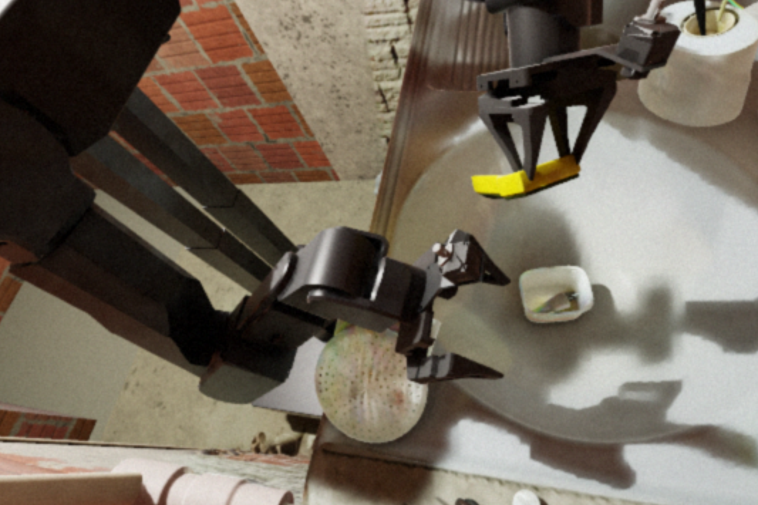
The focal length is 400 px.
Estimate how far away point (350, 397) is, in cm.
47.2
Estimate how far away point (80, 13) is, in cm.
38.4
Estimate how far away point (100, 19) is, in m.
0.402
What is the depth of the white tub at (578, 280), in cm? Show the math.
Physical size: about 12.2 cm
Edges: (521, 297), (591, 290)
Size in pixels = sqrt((591 - 521)^2 + (297 - 290)^2) = 70 px
Distance from the camera = focal length * physical size / size in pixels = 400 * 12.2 / 70 = 69.7 cm
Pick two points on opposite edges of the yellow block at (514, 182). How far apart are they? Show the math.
Physical size: about 11.1 cm
Edges: (476, 191), (579, 168)
Size in pixels = sqrt((579 - 476)^2 + (191 - 168)^2) = 106 px
